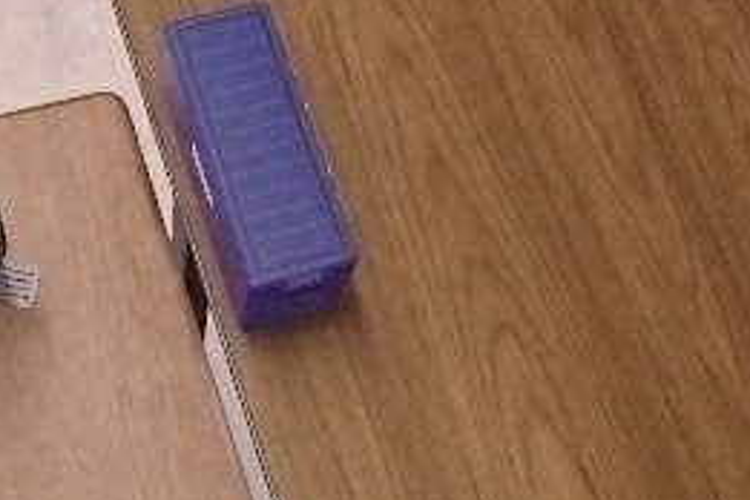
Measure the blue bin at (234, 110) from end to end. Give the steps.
True size ≈ 25.4 cm
Opposite edges: (208, 14), (306, 315)
Size in pixels = √((306 − 208)² + (315 − 14)²) = 317 px
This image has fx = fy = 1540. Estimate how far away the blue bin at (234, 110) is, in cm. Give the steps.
Depth = focal length × true size ÷ size in pixels = 1540 × 25.4 ÷ 317 = 123.4 cm
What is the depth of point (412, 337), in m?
1.282
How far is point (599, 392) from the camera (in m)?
1.289
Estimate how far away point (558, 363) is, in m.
1.293
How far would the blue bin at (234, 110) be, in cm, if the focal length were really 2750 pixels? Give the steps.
Depth = focal length × true size ÷ size in pixels = 2750 × 25.4 ÷ 317 = 220.3 cm
